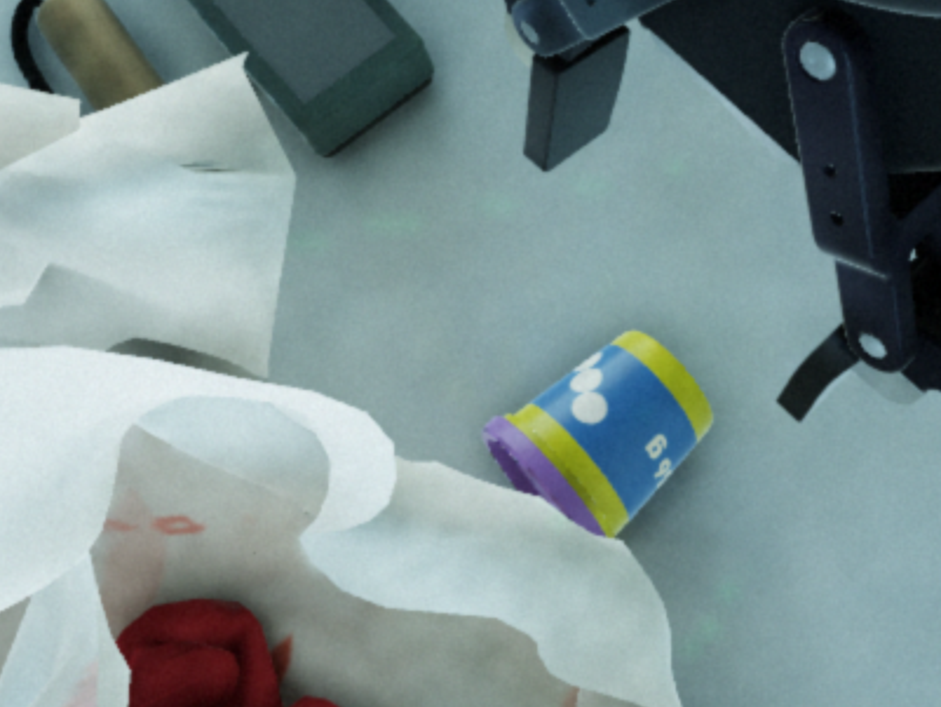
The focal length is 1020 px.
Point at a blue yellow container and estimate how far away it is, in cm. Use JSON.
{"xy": [630, 391], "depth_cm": 28.3}
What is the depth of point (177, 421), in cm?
16.8
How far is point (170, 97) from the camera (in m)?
0.121
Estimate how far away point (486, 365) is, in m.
0.330
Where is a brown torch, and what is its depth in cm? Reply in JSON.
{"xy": [83, 29], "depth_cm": 35.2}
